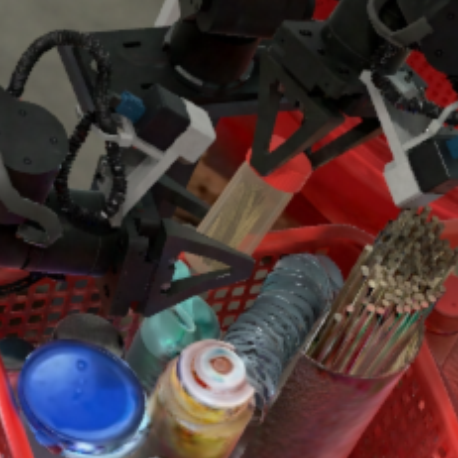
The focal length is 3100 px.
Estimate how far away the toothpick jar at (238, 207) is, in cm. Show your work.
Real size ≈ 4.0 cm
Edge pixels: (220, 194), (269, 229)
Size in pixels = √((269 − 220)² + (229 − 194)²) = 60 px
Depth = focal length × real size ÷ size in pixels = 3100 × 4.0 ÷ 60 = 206.7 cm
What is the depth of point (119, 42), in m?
2.377
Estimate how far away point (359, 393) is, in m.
2.156
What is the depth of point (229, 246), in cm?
208.1
